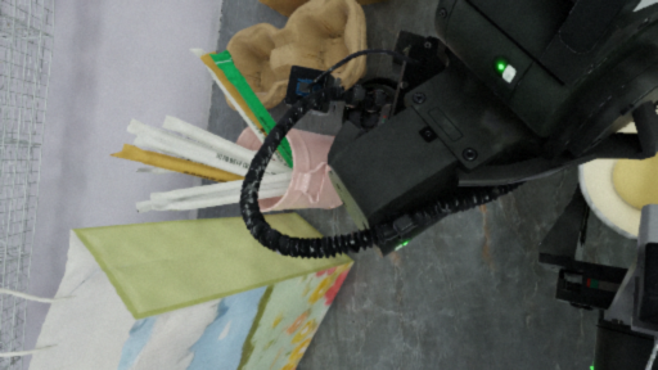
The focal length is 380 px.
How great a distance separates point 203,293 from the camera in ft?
0.962

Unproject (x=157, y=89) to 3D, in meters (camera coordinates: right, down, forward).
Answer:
(-0.268, -0.150, 0.601)

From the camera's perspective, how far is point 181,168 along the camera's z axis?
15.11 inches

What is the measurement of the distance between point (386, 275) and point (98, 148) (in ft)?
1.434

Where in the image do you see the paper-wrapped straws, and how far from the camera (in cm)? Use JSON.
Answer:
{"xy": [256, 129], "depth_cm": 39.0}

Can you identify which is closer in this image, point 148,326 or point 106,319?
point 148,326

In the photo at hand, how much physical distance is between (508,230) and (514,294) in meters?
0.060

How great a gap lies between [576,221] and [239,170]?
30.5 centimetres

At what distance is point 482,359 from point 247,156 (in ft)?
1.025

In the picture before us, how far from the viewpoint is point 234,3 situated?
1.987 ft

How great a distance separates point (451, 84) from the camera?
0.619ft

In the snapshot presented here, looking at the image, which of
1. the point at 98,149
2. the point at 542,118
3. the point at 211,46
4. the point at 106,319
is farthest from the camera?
the point at 211,46

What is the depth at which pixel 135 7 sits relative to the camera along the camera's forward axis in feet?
1.832

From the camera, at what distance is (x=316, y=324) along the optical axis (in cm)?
48.0

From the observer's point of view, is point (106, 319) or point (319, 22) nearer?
point (106, 319)

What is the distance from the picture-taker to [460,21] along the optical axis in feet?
0.504

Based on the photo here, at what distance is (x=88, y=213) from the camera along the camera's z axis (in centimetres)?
54.9

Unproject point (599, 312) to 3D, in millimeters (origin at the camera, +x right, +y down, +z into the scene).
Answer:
(172, 81, 244)
